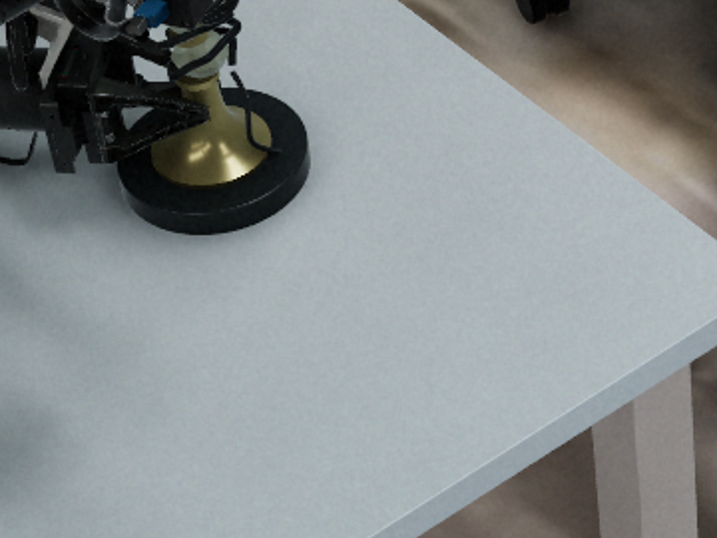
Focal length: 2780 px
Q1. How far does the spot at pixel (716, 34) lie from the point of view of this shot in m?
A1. 3.15 m

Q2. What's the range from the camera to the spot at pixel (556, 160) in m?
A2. 1.87 m

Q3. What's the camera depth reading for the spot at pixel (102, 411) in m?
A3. 1.74 m

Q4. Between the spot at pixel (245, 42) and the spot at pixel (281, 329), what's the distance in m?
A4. 0.30 m

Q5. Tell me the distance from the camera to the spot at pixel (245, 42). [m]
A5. 1.99 m

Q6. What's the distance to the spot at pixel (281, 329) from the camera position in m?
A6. 1.78 m

